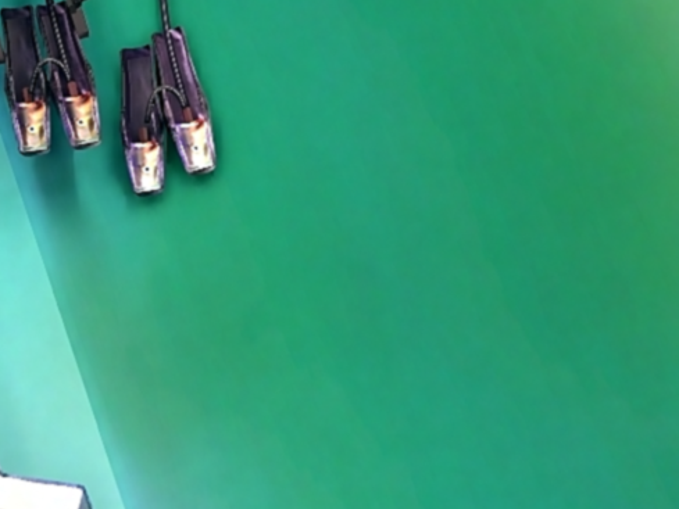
(1) In the actual world, the spot at (57, 450) is how far from the dark purple cable clamp @ (196, 126)? [cm]
Solution: 25
(2) What's the length of the vector from the spot at (0, 182) to the spot at (275, 280)? [cm]
Solution: 21
(3) How far does the spot at (147, 149) lie from the point of view of this shot? [cm]
Solution: 226
(4) What depth would a depth sensor at the camera report for the dark purple cable clamp @ (196, 126)? [cm]
Solution: 226
(5) How distant is the spot at (179, 280) from the spot at (264, 113)? [cm]
Solution: 14
(6) How far is the spot at (603, 46) from me, looking through this camera? [cm]
Solution: 226
(7) In this picture, how far from the camera is the spot at (264, 113)? [cm]
Solution: 227
